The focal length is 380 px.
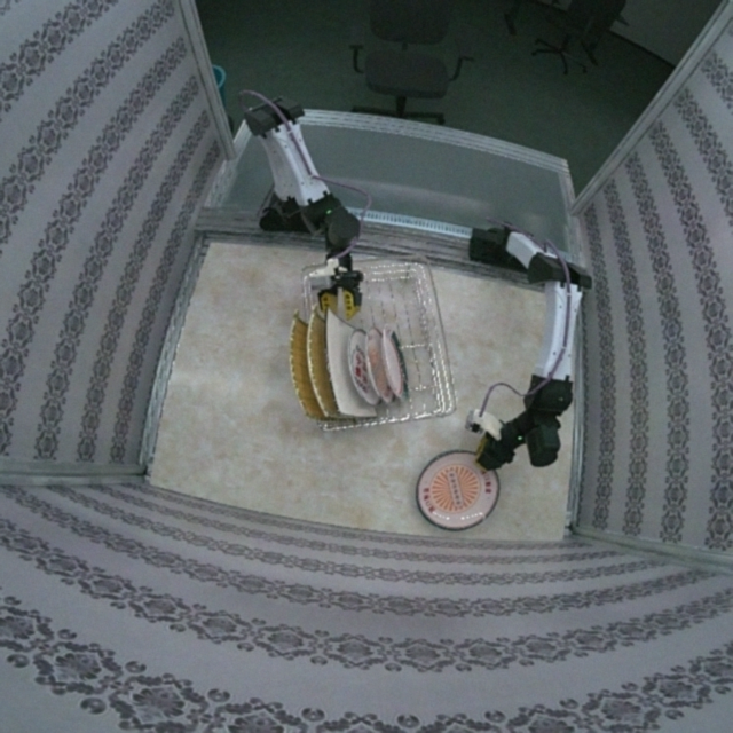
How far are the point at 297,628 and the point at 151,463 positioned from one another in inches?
30.15

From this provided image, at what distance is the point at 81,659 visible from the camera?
0.466ft

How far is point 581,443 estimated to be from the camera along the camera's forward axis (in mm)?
974

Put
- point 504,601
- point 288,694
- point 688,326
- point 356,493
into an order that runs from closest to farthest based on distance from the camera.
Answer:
point 288,694, point 504,601, point 688,326, point 356,493

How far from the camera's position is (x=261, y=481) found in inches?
34.09

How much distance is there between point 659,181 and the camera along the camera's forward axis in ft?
2.25

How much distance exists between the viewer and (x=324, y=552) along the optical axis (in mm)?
609

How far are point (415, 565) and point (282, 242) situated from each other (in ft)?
2.95

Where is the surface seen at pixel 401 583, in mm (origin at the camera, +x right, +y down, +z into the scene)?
(50, 311, 484)

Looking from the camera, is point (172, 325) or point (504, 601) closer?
point (504, 601)

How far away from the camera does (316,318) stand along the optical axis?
0.77m

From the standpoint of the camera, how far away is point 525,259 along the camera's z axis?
79.7 cm

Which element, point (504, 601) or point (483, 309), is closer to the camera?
point (504, 601)

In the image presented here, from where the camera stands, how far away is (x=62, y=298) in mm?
543

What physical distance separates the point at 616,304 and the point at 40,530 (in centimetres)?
129.2

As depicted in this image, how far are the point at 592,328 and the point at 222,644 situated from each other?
116.9cm

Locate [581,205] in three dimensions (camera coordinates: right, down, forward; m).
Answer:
(0.718, -0.538, 1.058)
